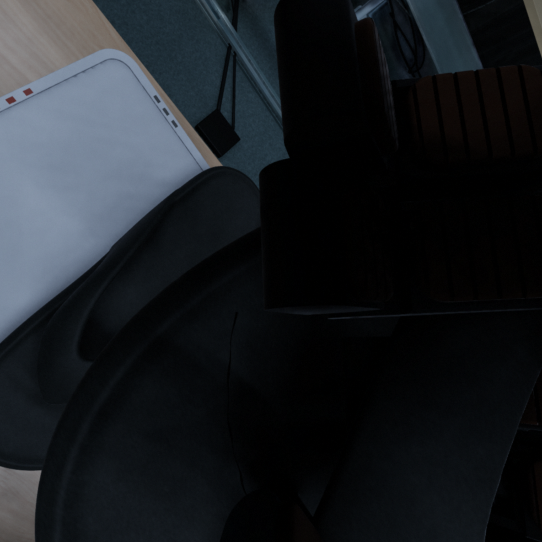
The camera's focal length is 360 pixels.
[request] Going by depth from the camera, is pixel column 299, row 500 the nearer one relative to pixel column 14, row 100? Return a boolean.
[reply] True
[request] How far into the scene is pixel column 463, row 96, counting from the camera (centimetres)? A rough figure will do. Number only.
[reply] 7
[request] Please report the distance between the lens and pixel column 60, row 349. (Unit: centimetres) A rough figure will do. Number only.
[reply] 22
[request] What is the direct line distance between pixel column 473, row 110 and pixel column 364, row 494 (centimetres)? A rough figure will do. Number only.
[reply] 8
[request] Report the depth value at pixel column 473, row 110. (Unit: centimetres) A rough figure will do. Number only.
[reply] 6
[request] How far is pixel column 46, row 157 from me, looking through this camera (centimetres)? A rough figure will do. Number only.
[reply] 27
